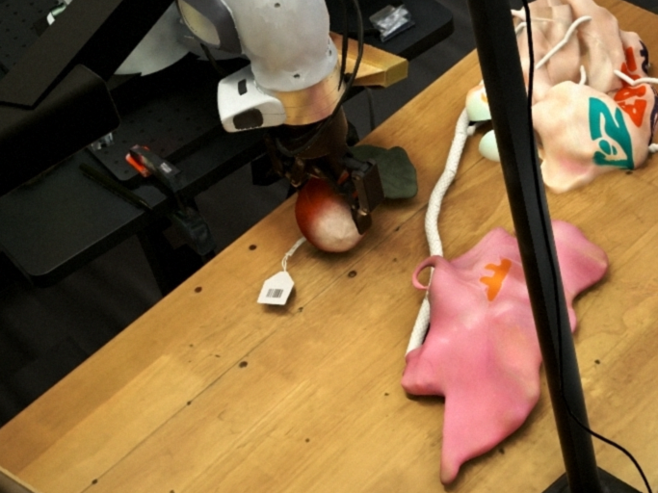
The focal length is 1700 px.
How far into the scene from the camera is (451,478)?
63.05 inches

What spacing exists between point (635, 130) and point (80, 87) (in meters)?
1.227

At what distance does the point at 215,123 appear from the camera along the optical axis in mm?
2004

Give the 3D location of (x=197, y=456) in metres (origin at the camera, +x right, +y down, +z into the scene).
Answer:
(-0.132, 0.213, 1.712)

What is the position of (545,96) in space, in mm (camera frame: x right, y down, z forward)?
(242, -168, 1895)

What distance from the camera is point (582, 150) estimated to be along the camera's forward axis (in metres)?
1.857

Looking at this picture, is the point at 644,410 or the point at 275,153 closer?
the point at 644,410

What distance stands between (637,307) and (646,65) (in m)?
0.351

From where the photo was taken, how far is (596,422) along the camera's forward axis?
163.1cm

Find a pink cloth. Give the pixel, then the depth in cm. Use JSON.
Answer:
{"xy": [490, 308], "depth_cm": 168.8}

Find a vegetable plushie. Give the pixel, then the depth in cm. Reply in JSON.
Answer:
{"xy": [331, 212], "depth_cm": 181.8}

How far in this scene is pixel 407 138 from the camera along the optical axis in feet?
6.495

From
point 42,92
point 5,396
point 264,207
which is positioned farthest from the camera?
point 264,207

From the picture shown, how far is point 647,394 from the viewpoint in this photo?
1.641 metres

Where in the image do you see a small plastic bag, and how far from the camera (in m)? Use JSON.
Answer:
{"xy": [397, 22], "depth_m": 2.083}

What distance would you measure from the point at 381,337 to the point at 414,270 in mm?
98

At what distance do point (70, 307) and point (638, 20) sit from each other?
1470mm

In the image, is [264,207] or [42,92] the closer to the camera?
[42,92]

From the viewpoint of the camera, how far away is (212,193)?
330.5 cm

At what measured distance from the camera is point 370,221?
1842 mm

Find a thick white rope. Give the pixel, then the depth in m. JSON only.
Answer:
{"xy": [431, 220], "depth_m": 1.856}
